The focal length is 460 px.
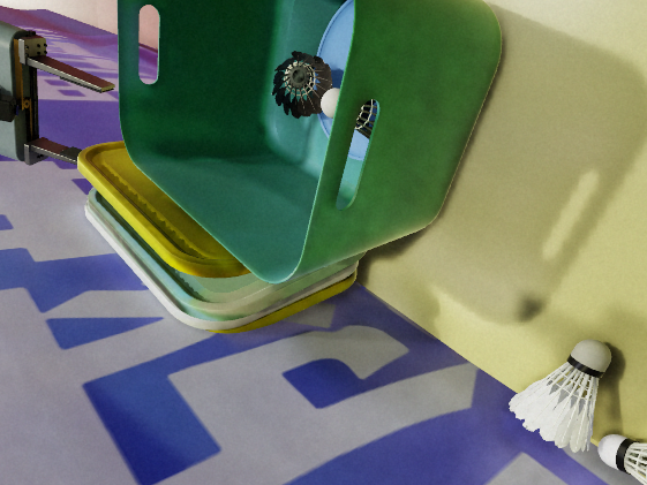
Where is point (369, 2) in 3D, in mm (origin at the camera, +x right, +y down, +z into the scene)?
(24, -127, 267)

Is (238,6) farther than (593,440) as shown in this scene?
Yes

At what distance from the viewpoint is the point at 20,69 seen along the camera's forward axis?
0.537m

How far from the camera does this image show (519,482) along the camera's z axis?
1.102ft

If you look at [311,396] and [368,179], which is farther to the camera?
[311,396]

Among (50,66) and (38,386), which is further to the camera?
(50,66)

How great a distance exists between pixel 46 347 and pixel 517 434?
1.287ft

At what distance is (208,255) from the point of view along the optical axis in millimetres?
418

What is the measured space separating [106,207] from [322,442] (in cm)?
39.2

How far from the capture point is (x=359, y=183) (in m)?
0.332

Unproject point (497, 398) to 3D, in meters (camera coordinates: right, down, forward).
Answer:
(0.161, 0.148, 0.426)

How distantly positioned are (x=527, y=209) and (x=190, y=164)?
35.8cm

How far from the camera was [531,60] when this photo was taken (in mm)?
391

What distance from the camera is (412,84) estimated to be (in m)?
0.322

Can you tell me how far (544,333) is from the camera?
40.9 centimetres

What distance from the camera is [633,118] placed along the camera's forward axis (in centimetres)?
34.6

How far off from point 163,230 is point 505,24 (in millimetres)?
345

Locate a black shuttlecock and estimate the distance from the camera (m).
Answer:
(313,105), 0.529 m
